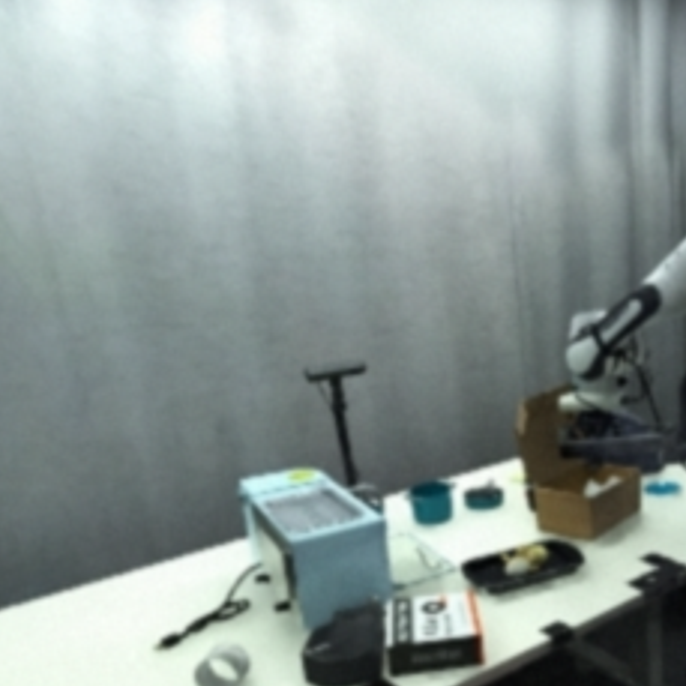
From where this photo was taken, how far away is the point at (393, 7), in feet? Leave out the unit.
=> 7.3
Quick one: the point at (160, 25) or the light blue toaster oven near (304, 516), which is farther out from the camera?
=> point at (160, 25)
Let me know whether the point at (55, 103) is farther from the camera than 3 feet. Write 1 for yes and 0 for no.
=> 1
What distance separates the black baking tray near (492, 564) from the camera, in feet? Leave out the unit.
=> 4.6
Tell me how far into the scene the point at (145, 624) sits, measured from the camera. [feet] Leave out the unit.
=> 4.6
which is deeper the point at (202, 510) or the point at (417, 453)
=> point at (417, 453)
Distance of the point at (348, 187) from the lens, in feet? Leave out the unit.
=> 7.2
